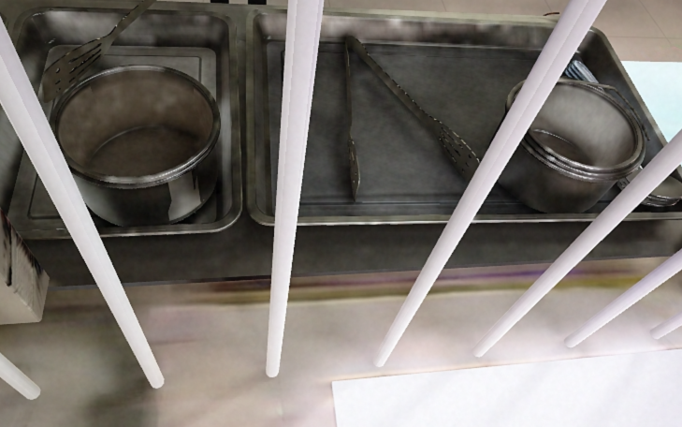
Comparing the steel pan at 581,112 and the steel pot at 102,111, the smaller distance from the camera belongs to the steel pot.
Along the camera's viewing axis, the spot at 403,175 is 70.7 centimetres out.
The distance separating the spot at 403,175 and the steel pot at 102,111 is roughly 38.3 centimetres.
Measured from the camera, the spot at 496,123 is 78.7 centimetres away.
